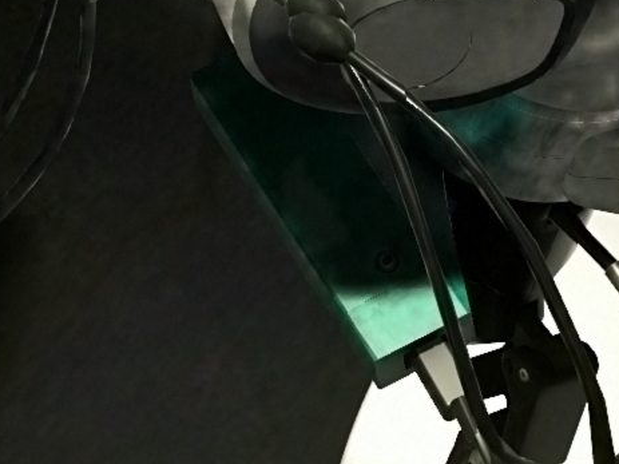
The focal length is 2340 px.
The camera depth at the spot at x=507, y=451 is 0.6 metres.
The camera depth at the spot at x=38, y=278 is 2.8 metres.
The camera depth at the spot at x=463, y=68 is 0.7 metres.
The camera depth at the spot at x=313, y=341 is 2.7 metres.
